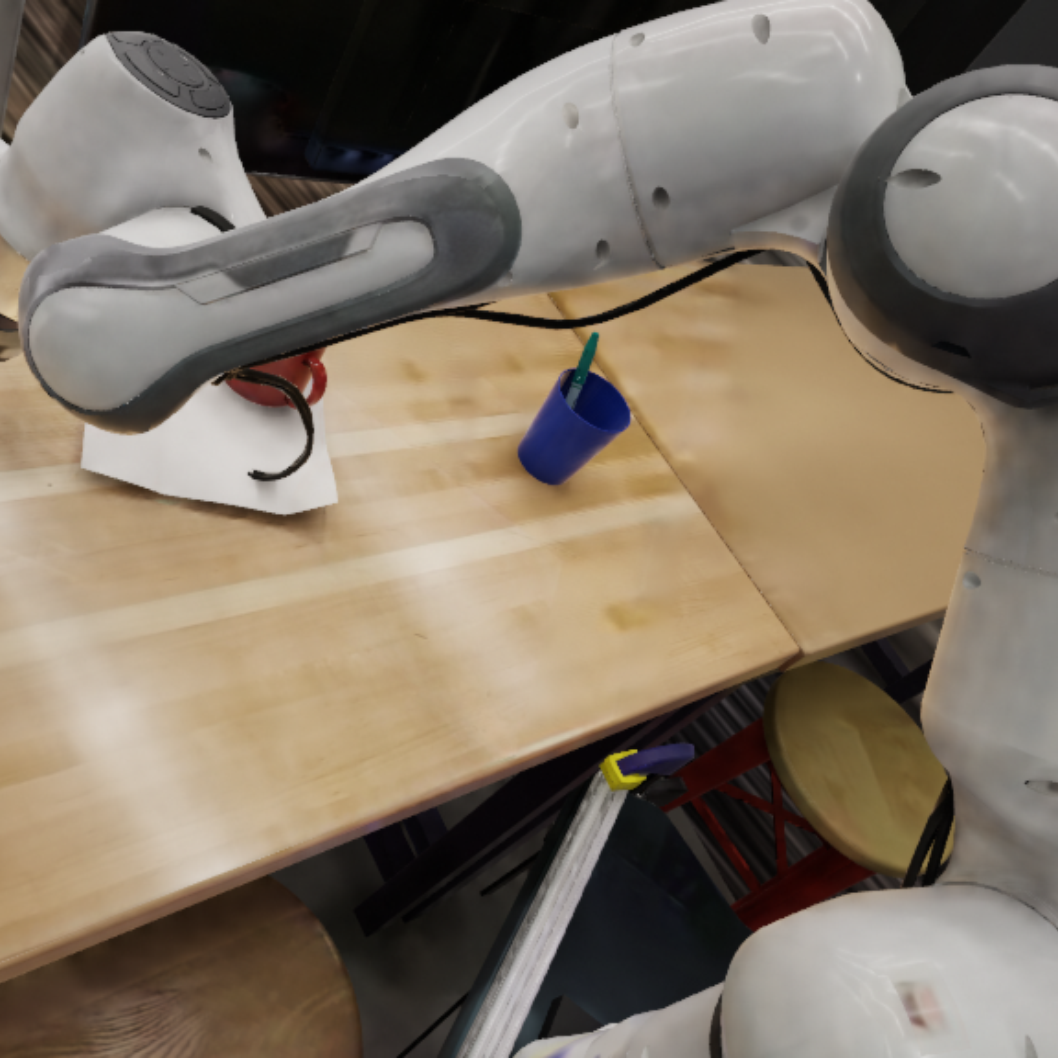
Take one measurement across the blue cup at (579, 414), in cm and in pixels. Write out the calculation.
Actual span ≈ 11.8 cm
Opposite edges: (525, 469), (610, 384)
Apparent span = √((610 - 525)² + (469 - 384)²) = 120 px
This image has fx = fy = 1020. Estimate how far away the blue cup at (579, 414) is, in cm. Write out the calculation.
Depth = focal length · actual span / apparent span = 1020 · 11.8 / 120 = 100.3 cm
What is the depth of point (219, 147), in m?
0.55
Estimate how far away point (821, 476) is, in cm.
127.0
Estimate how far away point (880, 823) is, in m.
1.42
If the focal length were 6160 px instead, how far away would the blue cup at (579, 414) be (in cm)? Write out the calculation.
Depth = focal length · actual span / apparent span = 6160 · 11.8 / 120 = 605.7 cm
